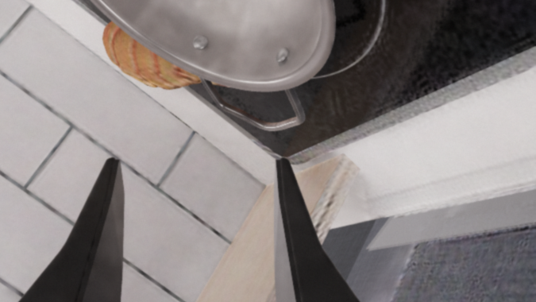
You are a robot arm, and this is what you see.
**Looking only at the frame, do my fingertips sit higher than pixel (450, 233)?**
Yes.

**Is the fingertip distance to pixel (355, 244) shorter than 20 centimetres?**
No.

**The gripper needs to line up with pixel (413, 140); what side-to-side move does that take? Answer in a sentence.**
To be in line with pixel (413, 140), the fingertips should slide 7.6 centimetres to the right.

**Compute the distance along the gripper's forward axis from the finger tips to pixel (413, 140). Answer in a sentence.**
Ignoring sideways offset, pixel (413, 140) is ahead of the fingertips along the gripper's pointing direction by 8.0 centimetres.

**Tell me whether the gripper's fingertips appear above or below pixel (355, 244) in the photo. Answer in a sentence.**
In the photo, the gripper's fingertips are above pixel (355, 244).

